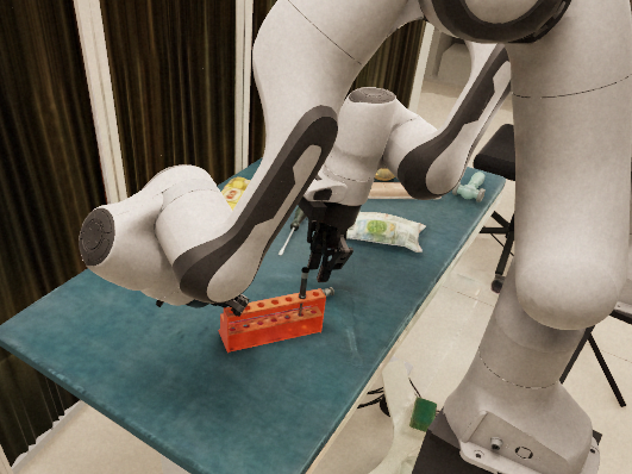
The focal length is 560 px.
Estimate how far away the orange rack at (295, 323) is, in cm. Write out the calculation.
Actual span ≈ 19.3 cm
Opposite edges: (219, 331), (324, 308)
Span in the image = √((324 - 219)² + (331 - 308)²) = 107 px
Depth = focal length × actual span / span in the image = 560 × 19.3 / 107 = 101.0 cm
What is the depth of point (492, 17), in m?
0.461
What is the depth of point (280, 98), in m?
0.550
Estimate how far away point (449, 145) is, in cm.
82.0
